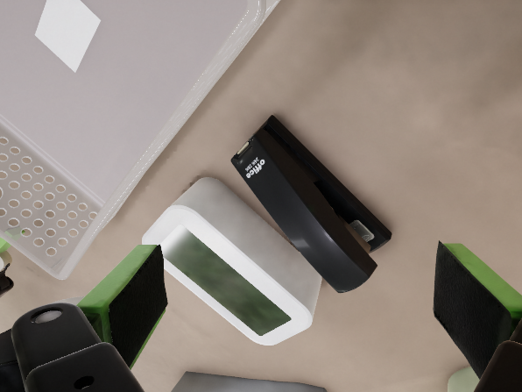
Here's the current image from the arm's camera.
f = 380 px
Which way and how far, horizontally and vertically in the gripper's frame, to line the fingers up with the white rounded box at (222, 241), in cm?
left by 4.9, down by 4.5

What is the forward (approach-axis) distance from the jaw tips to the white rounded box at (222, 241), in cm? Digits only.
12.7

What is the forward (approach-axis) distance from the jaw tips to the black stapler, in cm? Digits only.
9.6

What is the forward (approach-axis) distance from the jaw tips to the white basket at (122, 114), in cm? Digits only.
17.4

